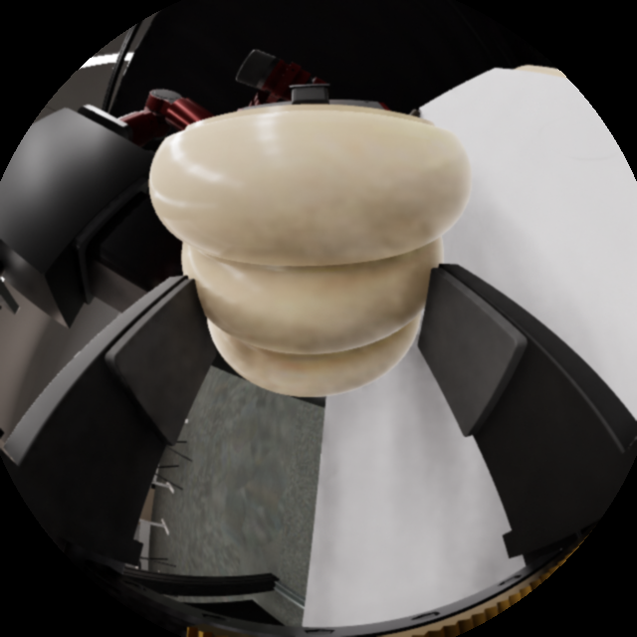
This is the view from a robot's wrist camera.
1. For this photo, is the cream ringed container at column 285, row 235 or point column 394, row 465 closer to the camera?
the cream ringed container at column 285, row 235
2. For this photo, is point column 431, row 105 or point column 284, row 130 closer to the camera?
point column 284, row 130
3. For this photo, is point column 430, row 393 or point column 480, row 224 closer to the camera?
point column 430, row 393
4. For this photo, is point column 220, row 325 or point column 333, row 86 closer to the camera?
point column 220, row 325
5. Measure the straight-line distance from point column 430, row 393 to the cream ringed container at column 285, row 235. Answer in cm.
approximately 13.5 centimeters
